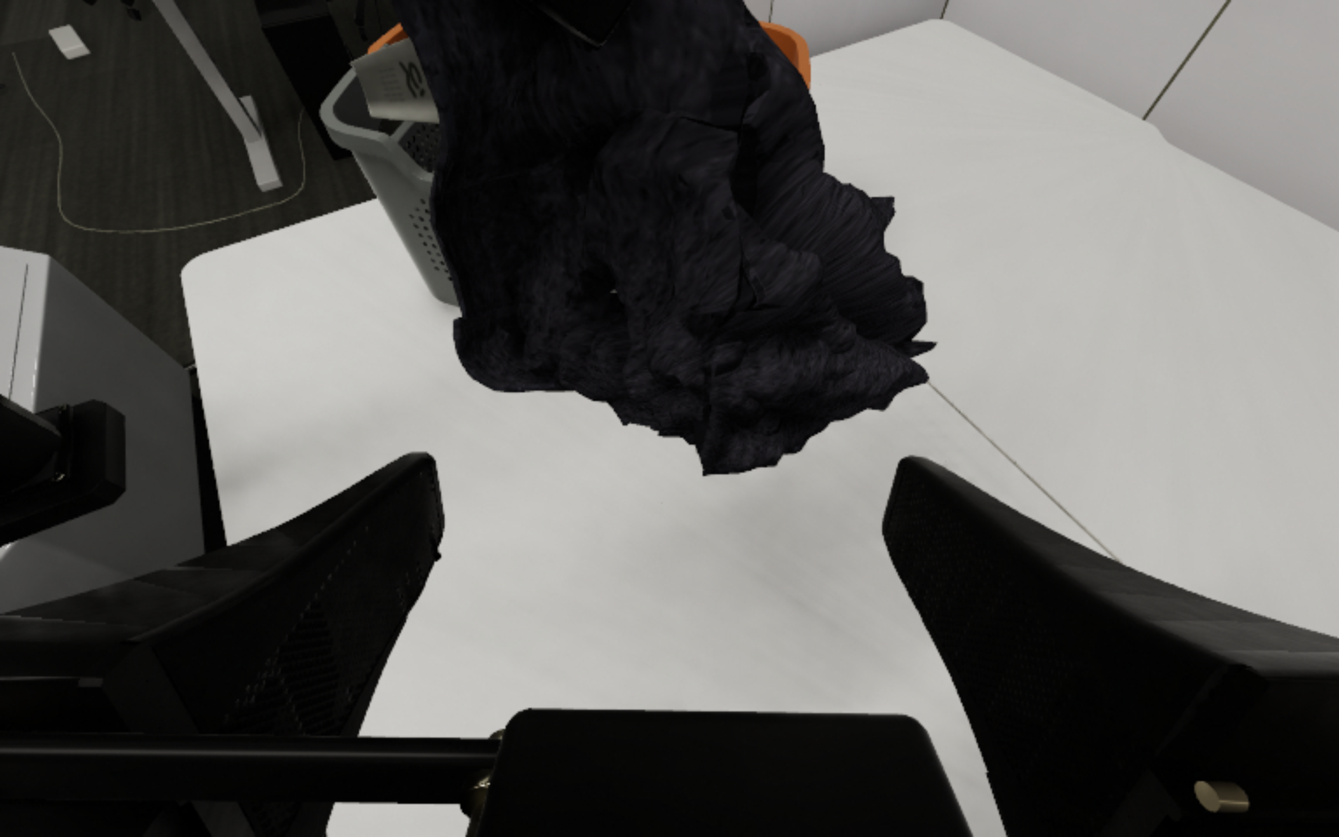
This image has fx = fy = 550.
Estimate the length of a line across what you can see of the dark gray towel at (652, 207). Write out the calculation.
Actual size ≈ 13.1 cm
Opposite edges: (451, 281), (824, 145)
Size in pixels = √((824 − 451)² + (281 − 145)²) = 397 px
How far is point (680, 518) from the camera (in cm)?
45.4
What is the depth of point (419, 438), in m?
0.495
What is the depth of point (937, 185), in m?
0.697
